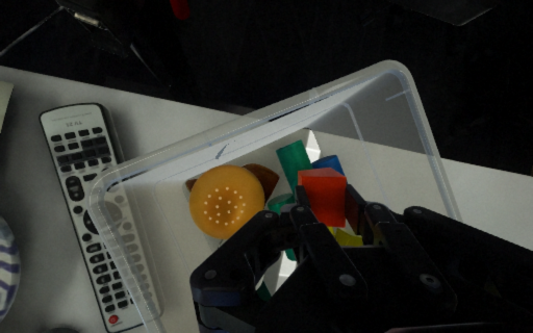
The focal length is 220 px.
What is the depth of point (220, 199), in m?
0.193
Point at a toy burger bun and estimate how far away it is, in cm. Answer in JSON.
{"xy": [231, 197], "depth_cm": 19.6}
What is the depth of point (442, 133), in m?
1.181
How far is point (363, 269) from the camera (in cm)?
8.1
